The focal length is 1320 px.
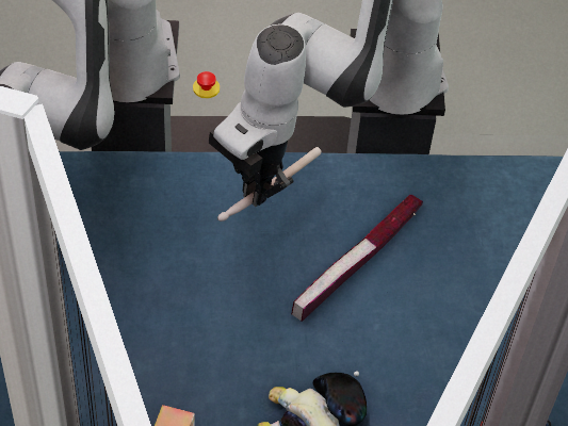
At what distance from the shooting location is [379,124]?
8.003ft

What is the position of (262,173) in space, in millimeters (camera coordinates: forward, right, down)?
(2090, -34, -63)

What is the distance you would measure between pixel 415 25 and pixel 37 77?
2.263ft

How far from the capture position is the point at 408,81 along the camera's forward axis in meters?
2.368

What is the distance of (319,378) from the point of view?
2.022m

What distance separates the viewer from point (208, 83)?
290.6cm

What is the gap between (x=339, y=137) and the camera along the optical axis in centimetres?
313.4

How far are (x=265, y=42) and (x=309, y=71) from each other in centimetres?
10.2

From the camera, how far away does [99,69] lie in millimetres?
1883

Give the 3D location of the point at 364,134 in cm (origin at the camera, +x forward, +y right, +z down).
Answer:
(246.3, 15.1, -14.6)

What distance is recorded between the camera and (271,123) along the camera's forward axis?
197.6 centimetres

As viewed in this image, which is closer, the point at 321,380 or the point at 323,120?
the point at 321,380

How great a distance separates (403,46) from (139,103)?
1.623 ft

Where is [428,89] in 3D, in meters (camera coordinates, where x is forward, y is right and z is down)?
(2.410, 0.265, -0.225)

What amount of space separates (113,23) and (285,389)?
0.706m

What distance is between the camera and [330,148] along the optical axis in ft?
10.209

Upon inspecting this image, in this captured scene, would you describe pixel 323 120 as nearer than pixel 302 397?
No

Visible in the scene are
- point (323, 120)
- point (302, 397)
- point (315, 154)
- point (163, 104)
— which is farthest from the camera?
point (323, 120)

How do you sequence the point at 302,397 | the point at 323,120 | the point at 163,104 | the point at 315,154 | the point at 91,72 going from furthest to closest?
the point at 323,120 → the point at 163,104 → the point at 315,154 → the point at 302,397 → the point at 91,72

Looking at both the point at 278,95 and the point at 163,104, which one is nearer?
the point at 278,95

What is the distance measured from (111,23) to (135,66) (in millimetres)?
107

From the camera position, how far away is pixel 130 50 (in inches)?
91.37

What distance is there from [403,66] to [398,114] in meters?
0.120
